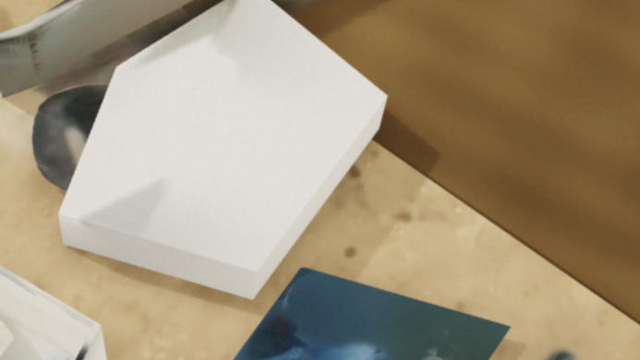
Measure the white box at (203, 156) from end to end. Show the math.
Physical size ≈ 12.4 cm
Endpoints: (126, 261), (301, 25)
Size in pixels = √((301 - 126)² + (261 - 25)²) = 294 px
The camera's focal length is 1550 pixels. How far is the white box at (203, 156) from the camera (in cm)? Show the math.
Depth = focal length · physical size / size in pixels = 1550 · 12.4 / 294 = 65.4 cm
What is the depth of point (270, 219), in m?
0.621
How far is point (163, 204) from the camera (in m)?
0.619
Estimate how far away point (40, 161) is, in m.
0.644
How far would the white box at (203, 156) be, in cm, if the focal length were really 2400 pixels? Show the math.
Depth = focal length · physical size / size in pixels = 2400 · 12.4 / 294 = 101.2 cm
